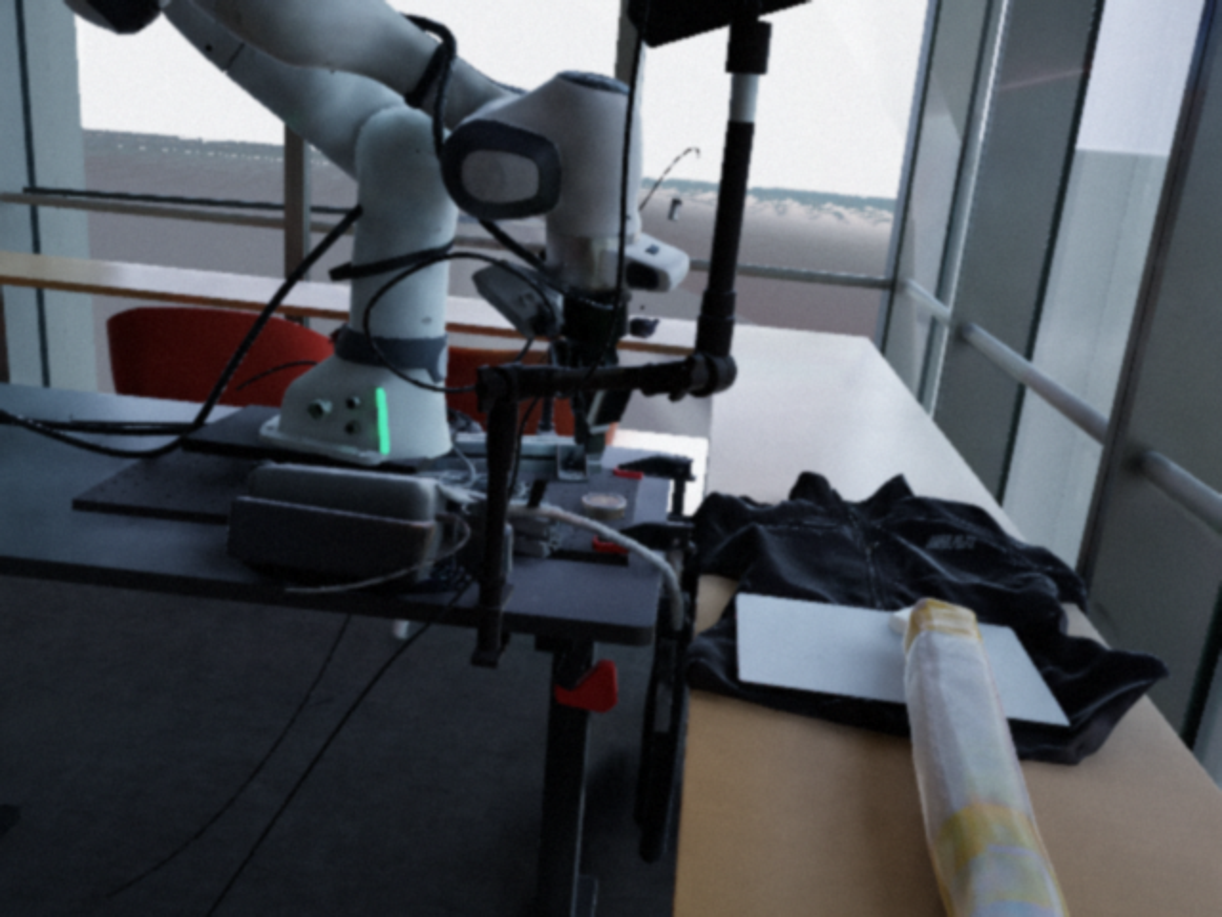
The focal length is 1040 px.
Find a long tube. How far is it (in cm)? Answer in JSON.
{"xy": [980, 866], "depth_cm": 65.9}
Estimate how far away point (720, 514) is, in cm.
136.9
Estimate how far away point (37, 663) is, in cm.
234.0
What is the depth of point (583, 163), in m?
0.891
